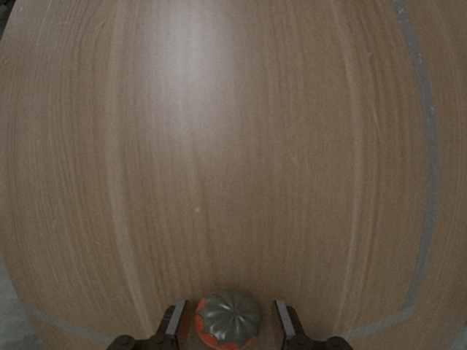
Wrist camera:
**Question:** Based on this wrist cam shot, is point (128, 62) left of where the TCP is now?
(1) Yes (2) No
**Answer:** (1)

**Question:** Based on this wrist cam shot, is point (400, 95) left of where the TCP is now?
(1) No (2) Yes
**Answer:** (1)

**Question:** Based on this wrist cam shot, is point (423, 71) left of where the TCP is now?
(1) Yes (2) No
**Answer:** (2)

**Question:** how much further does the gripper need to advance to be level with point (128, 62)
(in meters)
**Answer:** 0.015 meters.

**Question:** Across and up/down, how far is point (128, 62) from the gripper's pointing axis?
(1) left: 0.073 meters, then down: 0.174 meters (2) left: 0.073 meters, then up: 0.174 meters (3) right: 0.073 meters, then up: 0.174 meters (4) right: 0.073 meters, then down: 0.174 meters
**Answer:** (2)

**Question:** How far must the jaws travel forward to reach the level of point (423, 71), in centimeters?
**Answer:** 1.4 centimeters.

